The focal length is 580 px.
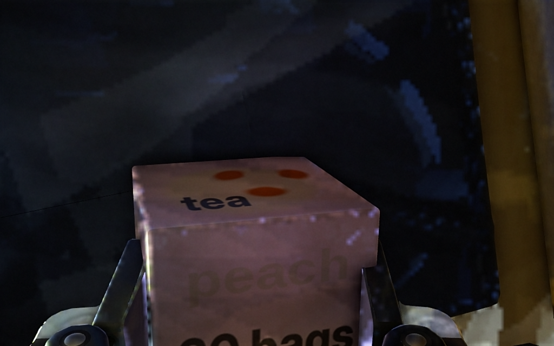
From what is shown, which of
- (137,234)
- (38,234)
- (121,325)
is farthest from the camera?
(38,234)

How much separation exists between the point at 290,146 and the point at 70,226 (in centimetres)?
7.6

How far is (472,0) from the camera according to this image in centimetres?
20.0

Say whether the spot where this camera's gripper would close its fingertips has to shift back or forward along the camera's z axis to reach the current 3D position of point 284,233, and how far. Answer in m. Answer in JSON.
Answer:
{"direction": "back", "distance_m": 0.030}

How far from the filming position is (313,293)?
135mm

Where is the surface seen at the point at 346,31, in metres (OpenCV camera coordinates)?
(0.021, -0.042, 0.171)

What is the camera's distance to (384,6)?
0.554 feet

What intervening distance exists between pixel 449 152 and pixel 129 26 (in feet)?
0.34

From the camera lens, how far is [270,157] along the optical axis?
0.18m

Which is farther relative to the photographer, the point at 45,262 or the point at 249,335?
the point at 45,262

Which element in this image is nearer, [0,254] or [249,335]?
[249,335]

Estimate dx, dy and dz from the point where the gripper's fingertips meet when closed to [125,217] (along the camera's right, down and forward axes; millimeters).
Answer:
(-42, -10, 27)

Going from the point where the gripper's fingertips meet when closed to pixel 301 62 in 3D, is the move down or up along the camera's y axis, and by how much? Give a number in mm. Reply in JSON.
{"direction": "up", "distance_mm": 57}

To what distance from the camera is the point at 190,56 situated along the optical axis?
0.17 meters

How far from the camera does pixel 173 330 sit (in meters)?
0.13

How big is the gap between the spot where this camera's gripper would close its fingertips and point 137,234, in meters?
0.03

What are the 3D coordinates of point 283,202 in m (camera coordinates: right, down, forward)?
(0.002, 0.007, 0.139)

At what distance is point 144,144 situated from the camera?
18.0cm

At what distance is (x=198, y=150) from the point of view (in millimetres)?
180

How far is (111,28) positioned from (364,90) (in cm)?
7.8

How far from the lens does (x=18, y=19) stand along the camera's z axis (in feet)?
0.56

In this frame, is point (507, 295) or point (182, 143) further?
point (507, 295)

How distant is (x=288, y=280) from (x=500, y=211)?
0.12 m

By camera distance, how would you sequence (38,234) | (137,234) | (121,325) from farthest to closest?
(38,234)
(137,234)
(121,325)

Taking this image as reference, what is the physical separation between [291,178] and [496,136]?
9.5 centimetres

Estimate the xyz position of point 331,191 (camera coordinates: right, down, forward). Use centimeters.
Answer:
(1.4, 0.5, 14.8)

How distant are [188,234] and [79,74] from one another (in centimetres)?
7.9
